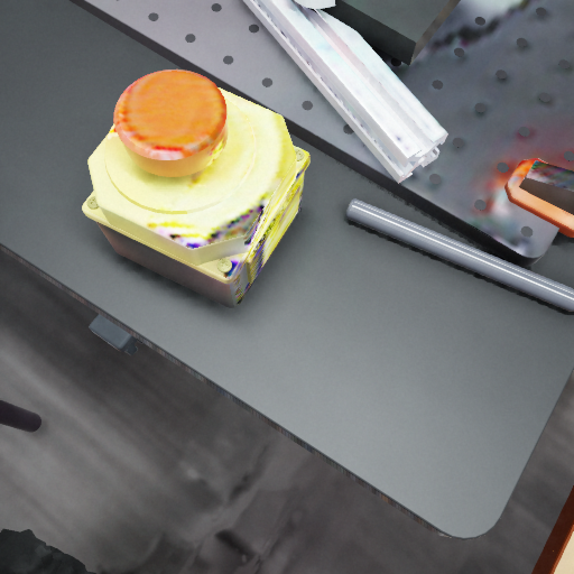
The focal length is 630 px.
The difference in camera distance, point (66, 528) minus the pen at (522, 278), is 798 mm.
The picture puts the stop button at (200, 203) at a depth of 244 mm.
The camera is separated from point (252, 158) by 252 mm.
The camera is separated from point (509, 444) by 289 mm.
As far as I can tell, point (520, 377) is 300 mm from the camera.
Point (144, 198) sits 244 mm from the camera.
